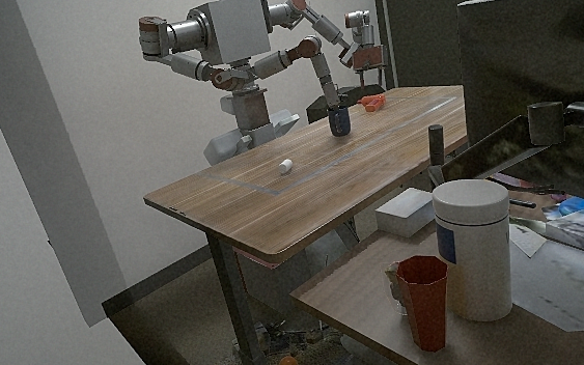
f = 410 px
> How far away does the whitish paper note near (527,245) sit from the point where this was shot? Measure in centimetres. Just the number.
88.3
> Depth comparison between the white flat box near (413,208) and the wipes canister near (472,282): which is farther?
white flat box
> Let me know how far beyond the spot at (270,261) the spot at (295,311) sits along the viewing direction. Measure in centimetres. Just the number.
116.0
